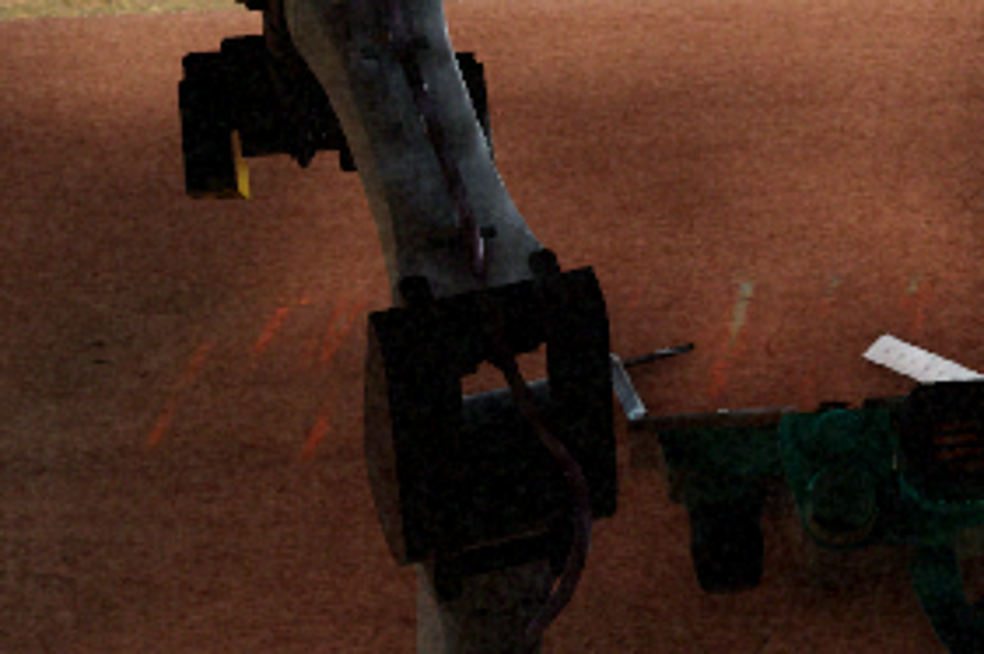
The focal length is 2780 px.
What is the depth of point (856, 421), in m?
1.566
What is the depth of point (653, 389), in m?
1.760
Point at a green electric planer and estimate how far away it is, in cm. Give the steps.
Location: (943, 477)
Edges: (915, 388), (948, 650)
Span in the image = √((948 − 915)² + (650 − 388)²) = 264 px
Actual span ≈ 15.5 cm
Distance = focal length × actual span ÷ span in the image = 2780 × 15.5 ÷ 264 = 163.2 cm
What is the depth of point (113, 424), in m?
1.715
